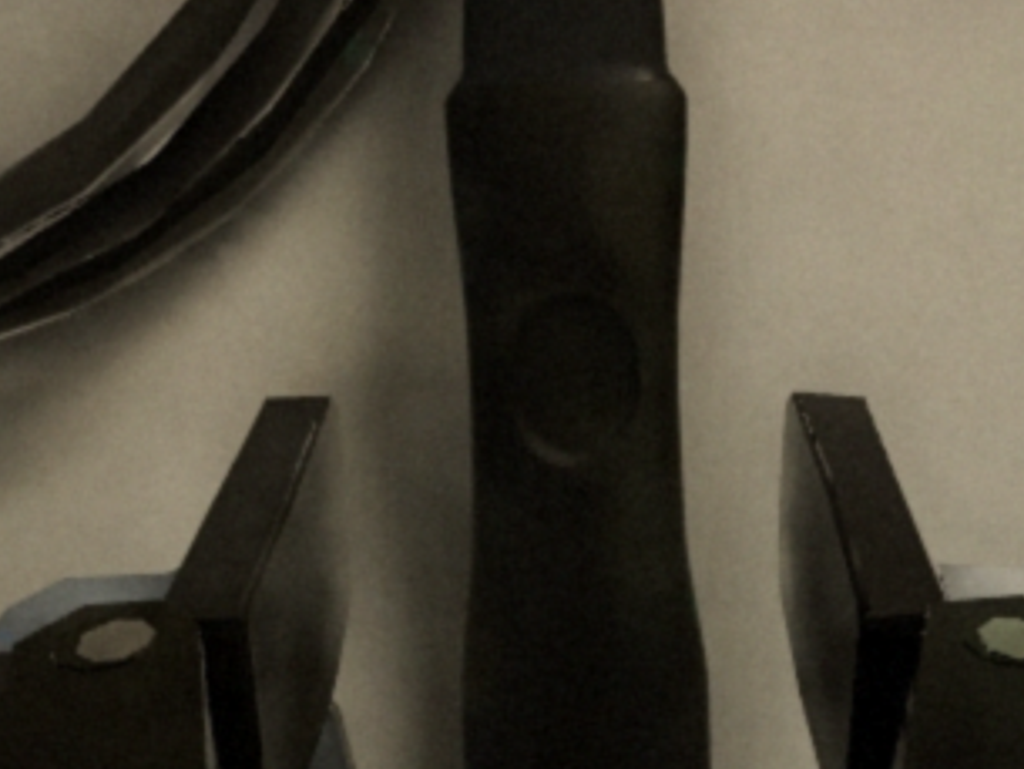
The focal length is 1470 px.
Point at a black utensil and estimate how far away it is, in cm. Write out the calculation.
Pixel: (528, 172)
Edge pixels: (467, 355), (677, 349)
Span in pixels = sqrt((677 - 467)**2 + (355 - 349)**2) = 210 px
Physical span ~ 2.2 cm
Distance = focal length * physical span / span in pixels = 1470 * 2.2 / 210 = 15.4 cm
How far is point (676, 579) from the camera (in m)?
0.159
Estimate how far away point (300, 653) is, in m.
0.114
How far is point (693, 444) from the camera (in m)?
0.181
